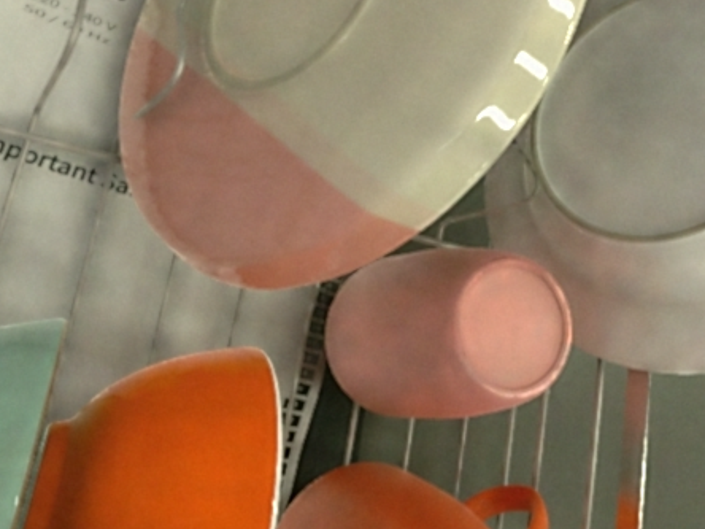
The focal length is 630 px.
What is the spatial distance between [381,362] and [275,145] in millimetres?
93

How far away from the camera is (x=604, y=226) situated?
0.805 feet

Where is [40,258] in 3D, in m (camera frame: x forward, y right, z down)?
(0.291, -0.121, -0.003)

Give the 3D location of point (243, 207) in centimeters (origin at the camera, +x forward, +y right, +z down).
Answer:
(20.8, -3.1, -1.8)

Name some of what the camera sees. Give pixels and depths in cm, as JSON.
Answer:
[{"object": "pink cup", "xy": [391, 321], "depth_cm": 23.8}, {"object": "orange bowl", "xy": [181, 517], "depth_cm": 18.1}]

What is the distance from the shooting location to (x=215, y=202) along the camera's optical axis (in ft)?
0.717

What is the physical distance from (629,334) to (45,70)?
276 mm

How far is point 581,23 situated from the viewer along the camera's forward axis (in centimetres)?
31.6

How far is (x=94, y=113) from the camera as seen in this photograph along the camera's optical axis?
0.304 metres

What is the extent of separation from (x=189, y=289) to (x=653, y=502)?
0.318 m

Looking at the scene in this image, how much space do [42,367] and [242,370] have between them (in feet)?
0.176

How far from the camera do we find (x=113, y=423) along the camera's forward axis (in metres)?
0.201

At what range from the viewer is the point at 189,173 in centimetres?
23.2

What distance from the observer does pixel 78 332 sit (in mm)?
292

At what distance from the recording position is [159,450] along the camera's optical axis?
19.0 cm
